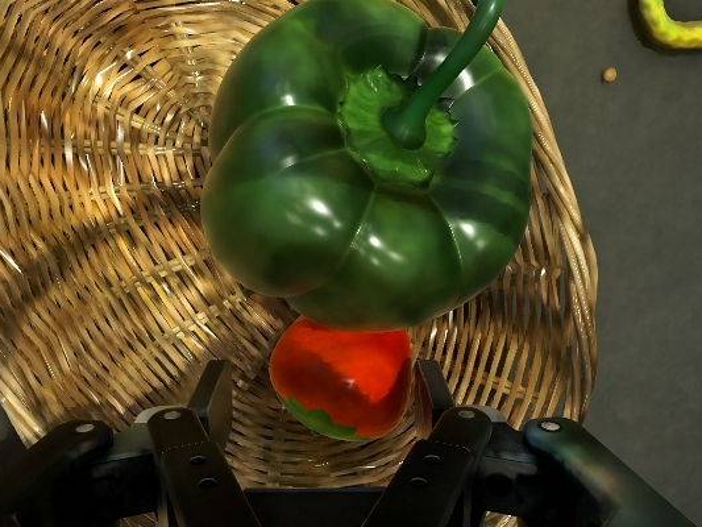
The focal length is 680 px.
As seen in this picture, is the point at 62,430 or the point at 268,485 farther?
the point at 268,485

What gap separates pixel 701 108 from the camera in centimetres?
26.2

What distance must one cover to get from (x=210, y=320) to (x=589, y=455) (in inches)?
5.14

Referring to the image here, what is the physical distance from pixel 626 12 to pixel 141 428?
216mm

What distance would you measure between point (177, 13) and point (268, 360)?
0.116m

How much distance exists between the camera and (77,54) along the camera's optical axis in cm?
19.9

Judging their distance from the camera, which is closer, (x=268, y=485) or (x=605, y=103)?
(x=268, y=485)

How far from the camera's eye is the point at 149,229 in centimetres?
21.8

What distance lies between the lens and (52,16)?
18.5cm

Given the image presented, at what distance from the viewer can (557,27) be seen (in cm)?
24.3

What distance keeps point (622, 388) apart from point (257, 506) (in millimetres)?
196

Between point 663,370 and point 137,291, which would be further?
point 663,370

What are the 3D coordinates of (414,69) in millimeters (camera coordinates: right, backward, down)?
(15, -161, -46)

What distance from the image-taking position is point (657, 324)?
27.6 centimetres

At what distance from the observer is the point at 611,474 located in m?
0.136

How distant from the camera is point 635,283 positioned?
0.885 ft

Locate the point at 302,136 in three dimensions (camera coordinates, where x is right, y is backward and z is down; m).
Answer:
(-0.010, -0.138, -0.026)
